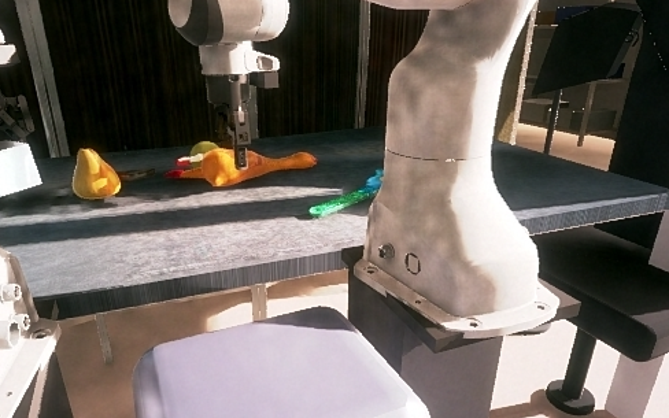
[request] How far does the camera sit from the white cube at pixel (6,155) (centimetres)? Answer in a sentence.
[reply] The depth of the white cube at pixel (6,155) is 69 centimeters.
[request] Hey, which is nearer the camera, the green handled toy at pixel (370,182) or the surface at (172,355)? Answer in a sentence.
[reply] The green handled toy at pixel (370,182) and the surface at (172,355) differ in depth, and the closer of them is the surface at (172,355).
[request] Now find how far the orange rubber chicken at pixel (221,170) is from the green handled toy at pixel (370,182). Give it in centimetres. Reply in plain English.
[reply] Straight-line distance, the green handled toy at pixel (370,182) to the orange rubber chicken at pixel (221,170): 27 centimeters.
